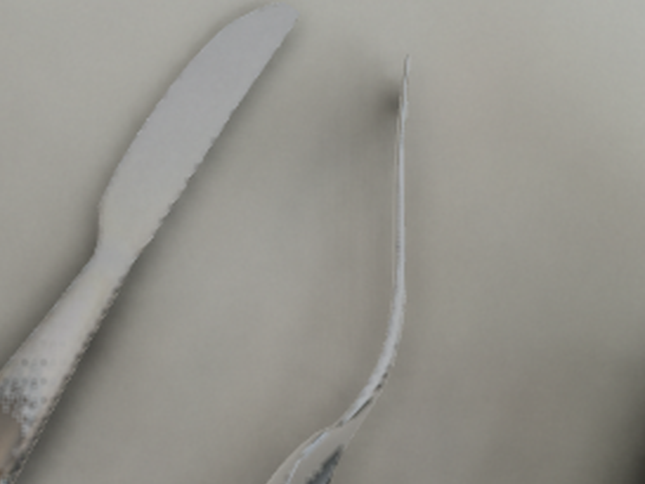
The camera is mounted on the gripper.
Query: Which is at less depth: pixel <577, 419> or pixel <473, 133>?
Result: pixel <577, 419>
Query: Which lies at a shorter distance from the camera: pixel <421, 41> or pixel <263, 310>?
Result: pixel <263, 310>
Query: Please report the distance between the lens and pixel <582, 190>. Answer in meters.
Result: about 0.241 metres
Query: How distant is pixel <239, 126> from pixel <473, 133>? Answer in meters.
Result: about 0.086 metres
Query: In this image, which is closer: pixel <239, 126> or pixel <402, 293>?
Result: pixel <402, 293>
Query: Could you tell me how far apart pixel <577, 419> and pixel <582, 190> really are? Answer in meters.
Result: about 0.085 metres
